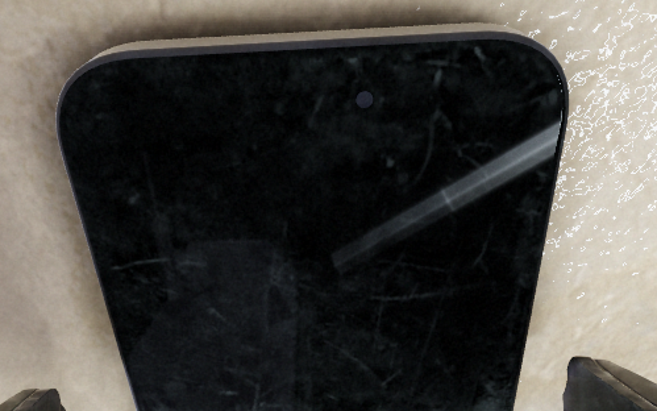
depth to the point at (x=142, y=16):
8.1 centimetres
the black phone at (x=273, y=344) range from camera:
9.6 centimetres
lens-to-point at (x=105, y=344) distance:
10.7 centimetres
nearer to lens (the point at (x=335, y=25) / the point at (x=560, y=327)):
the point at (x=335, y=25)
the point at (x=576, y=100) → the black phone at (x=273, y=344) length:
6.3 centimetres
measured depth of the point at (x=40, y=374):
11.0 centimetres
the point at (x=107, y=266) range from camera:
8.7 centimetres
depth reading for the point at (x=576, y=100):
9.0 centimetres
